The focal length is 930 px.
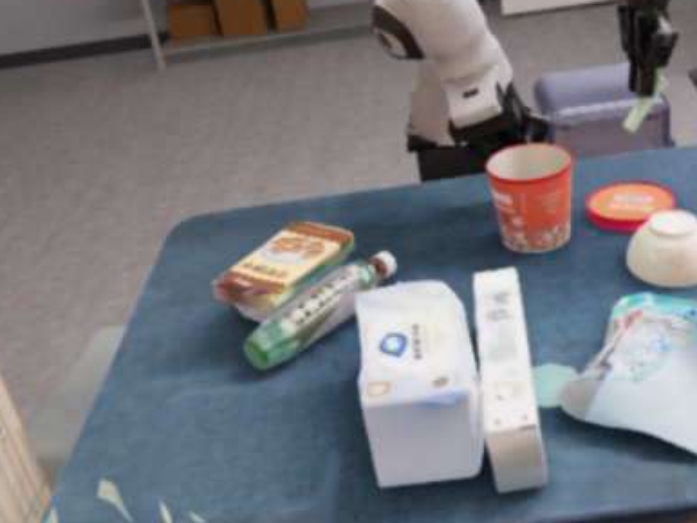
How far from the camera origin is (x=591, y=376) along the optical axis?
0.896m

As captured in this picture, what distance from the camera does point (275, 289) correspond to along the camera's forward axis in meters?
1.074

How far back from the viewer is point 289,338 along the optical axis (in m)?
1.065

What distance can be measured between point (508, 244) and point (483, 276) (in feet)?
0.634

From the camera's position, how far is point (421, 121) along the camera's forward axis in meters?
1.539

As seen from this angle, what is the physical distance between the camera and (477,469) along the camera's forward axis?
871mm

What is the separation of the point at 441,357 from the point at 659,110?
810 millimetres

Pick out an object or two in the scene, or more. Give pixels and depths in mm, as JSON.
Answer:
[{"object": "beige bowl", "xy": [688, 246], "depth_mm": 1066}, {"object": "red instant noodle bucket", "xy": [529, 208], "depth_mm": 1156}, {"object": "lavender tissue pack", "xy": [439, 397], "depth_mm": 826}, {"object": "white long box", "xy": [517, 412], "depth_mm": 828}]

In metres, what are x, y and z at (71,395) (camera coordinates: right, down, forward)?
(-0.547, 0.265, 1.912)

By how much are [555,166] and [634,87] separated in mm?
148

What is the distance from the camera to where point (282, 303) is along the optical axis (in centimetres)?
110.0

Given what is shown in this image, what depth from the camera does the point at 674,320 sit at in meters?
0.954

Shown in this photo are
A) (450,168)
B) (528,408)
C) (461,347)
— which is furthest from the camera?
(450,168)

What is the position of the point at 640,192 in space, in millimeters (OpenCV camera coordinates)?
(404, -96, 1264)

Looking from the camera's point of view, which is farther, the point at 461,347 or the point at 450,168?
the point at 450,168

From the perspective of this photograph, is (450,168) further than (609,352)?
Yes

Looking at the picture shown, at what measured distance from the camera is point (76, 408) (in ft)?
6.143

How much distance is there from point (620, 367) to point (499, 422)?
0.518 ft
